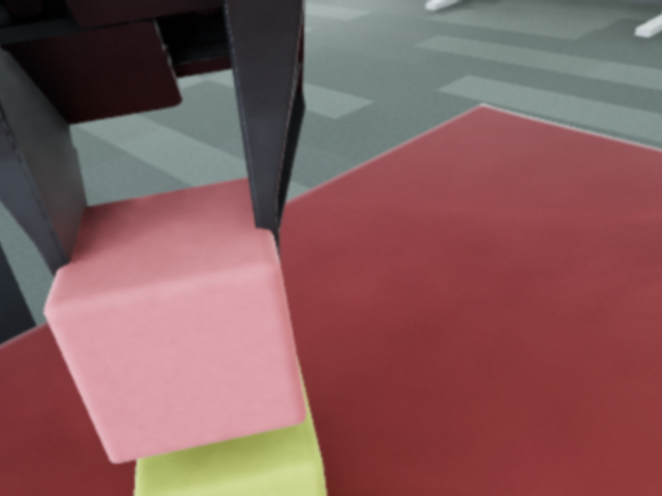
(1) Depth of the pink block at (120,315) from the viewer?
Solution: 6.2 inches
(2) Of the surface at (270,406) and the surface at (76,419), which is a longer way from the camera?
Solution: The surface at (76,419)
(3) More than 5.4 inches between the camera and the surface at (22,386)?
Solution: Yes
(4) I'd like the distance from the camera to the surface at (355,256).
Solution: 15.8 inches
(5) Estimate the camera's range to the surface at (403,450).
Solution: 10.7 inches
